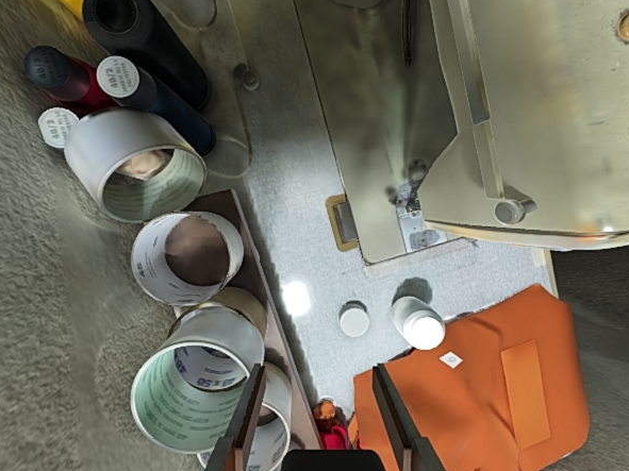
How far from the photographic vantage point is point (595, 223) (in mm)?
105

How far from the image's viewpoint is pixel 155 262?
212 mm

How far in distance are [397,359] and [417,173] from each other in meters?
0.27

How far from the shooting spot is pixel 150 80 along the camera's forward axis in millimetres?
165

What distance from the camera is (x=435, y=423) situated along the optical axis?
1.075ft

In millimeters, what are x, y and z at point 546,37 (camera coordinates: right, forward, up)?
(102, 97, 88)

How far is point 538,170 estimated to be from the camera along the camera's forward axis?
11.8 cm

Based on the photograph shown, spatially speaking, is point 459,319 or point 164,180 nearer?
point 164,180

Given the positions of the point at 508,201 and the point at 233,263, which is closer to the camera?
the point at 508,201

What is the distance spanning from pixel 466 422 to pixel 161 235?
460 millimetres

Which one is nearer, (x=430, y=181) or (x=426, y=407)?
(x=430, y=181)

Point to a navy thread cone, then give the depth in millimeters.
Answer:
[115,81], 152 millimeters

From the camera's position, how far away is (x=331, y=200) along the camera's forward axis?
306 mm

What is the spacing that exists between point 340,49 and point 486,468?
25.10 inches

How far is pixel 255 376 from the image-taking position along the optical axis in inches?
5.06

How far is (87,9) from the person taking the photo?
166 millimetres

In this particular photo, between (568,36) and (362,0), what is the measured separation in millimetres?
285

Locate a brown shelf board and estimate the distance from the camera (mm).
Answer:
(252, 272), 239 mm

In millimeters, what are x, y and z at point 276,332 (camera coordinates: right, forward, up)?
(-43, 249, -105)

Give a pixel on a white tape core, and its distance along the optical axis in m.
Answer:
(174, 187), 0.224 m
